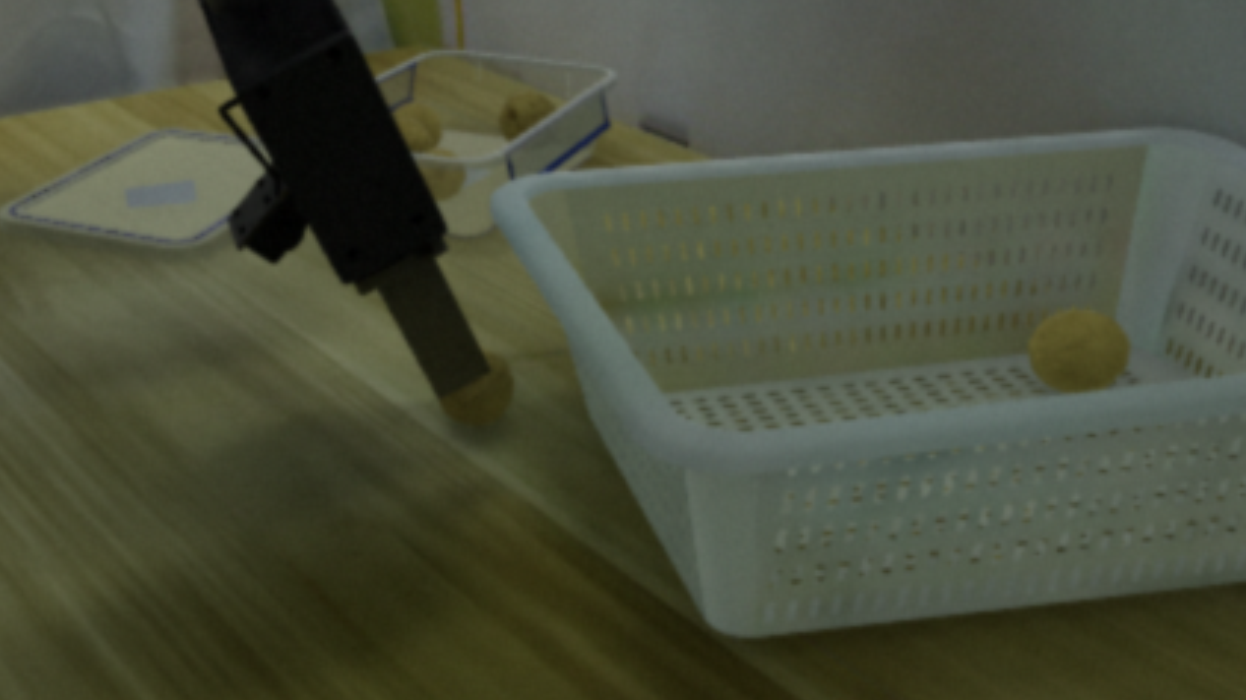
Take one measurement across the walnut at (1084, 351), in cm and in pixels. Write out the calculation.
Physical span ≈ 4.5 cm
Edges: (1027, 351), (1130, 351)
Span in the image = 1130 - 1027 = 103 px
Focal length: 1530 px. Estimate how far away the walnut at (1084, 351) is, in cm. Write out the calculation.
Distance from the camera = focal length * physical span / span in the image = 1530 * 4.5 / 103 = 66.8 cm
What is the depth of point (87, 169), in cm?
98.2
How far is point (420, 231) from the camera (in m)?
0.55
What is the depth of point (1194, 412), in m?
0.50
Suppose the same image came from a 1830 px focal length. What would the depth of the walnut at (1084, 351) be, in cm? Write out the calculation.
Distance from the camera = focal length * physical span / span in the image = 1830 * 4.5 / 103 = 80.0 cm
